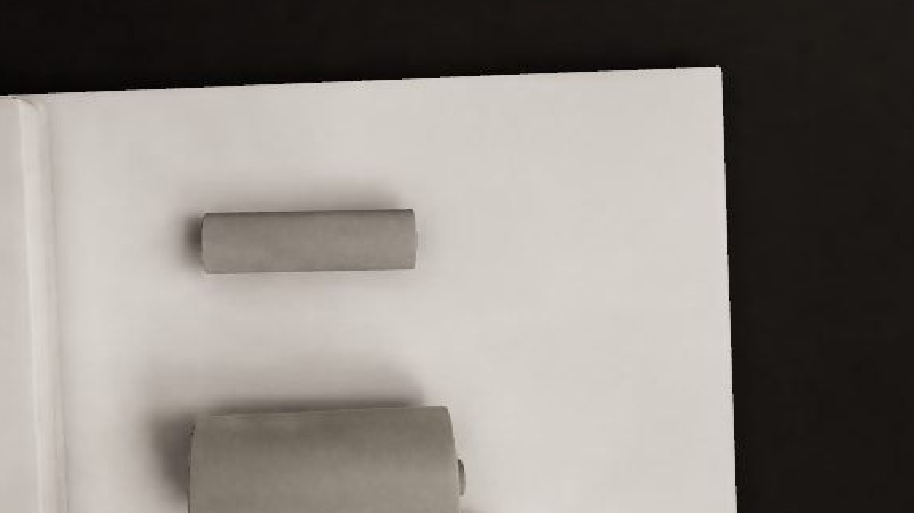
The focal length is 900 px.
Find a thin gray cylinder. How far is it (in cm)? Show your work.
Pixel: (275, 241)
Opposite edges: (201, 243), (417, 239)
Apparent size = √((417 - 201)² + (243 - 239)²) = 216 px
Actual size ≈ 5.0 cm
Distance = focal length · actual size / apparent size = 900 · 5.0 / 216 = 20.8 cm
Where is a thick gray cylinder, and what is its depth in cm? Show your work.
Pixel: (417, 473)
Opposite edges: (188, 491), (465, 478)
Apparent size = √((465 - 188)² + (491 - 478)²) = 277 px
Actual size ≈ 5.9 cm
Distance = focal length · actual size / apparent size = 900 · 5.9 / 277 = 19.2 cm
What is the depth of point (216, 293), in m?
0.22
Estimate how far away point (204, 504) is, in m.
0.19
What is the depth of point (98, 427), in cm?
22.1
